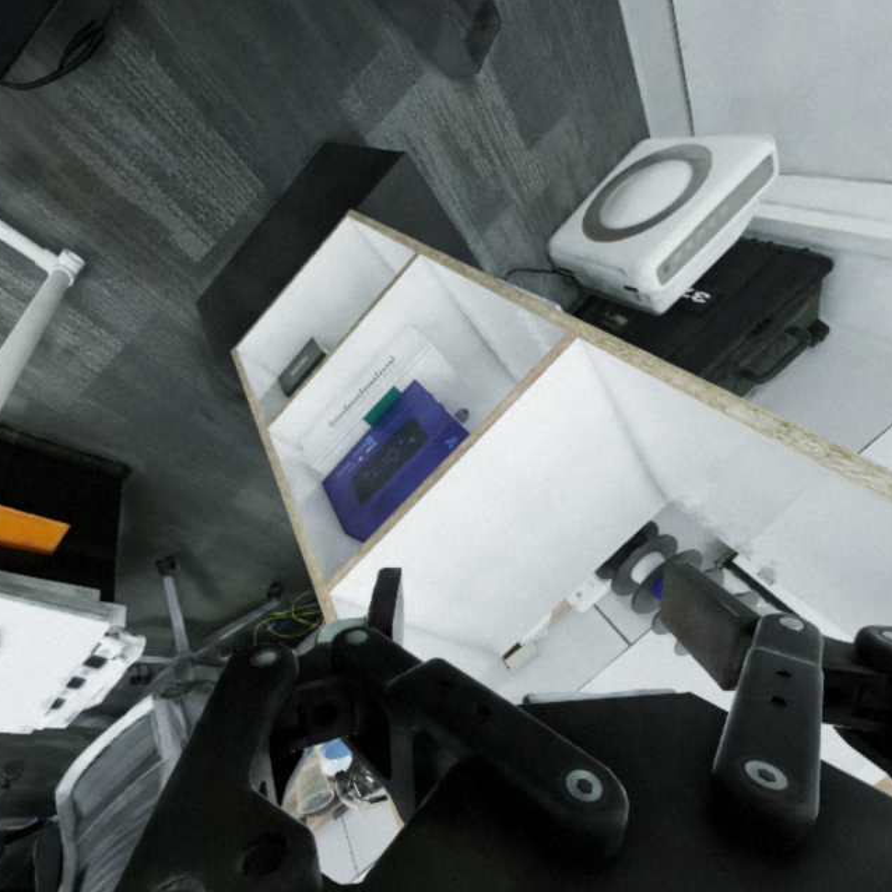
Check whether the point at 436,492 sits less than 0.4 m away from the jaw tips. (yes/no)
Yes.

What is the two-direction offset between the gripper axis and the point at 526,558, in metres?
It's 0.068 m right and 0.130 m down in the gripper's frame.

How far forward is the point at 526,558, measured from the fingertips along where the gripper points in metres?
Still 0.310 m.

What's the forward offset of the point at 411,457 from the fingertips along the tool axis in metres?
0.362 m or so.

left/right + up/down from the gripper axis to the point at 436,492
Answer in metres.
The sideways and vertical offset from the gripper's axis to the point at 436,492 is 0.028 m left and 0.033 m down.

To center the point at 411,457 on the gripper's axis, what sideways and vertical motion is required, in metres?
The sideways and vertical offset from the gripper's axis to the point at 411,457 is 0.053 m left and 0.032 m down.

